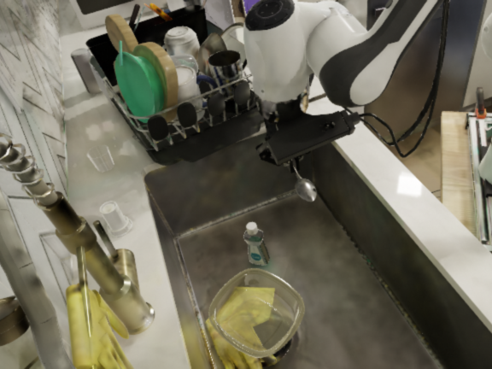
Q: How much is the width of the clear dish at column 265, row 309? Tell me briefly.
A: Approximately 17 cm.
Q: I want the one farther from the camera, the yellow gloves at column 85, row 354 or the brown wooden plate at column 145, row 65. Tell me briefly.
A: The brown wooden plate lies farther out.
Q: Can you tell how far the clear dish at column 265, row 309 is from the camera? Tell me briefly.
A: About 87 cm.
